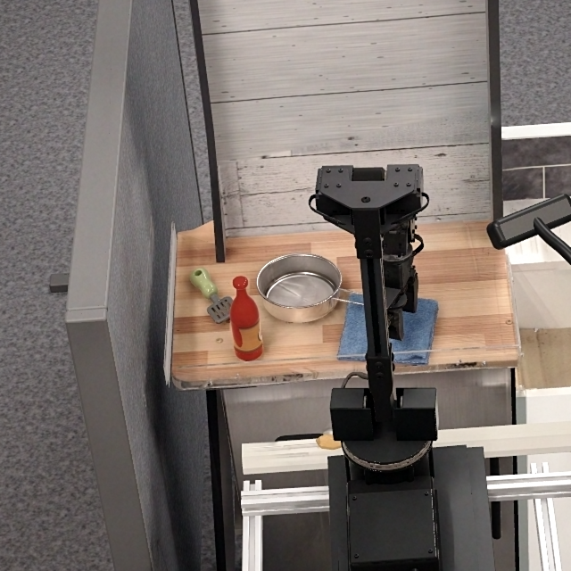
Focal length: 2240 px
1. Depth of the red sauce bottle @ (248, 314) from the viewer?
8.3 ft
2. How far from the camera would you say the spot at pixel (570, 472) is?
7.9 ft
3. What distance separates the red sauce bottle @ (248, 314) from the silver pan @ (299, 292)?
0.5 ft
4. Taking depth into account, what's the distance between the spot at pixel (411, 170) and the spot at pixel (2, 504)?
4.2 ft
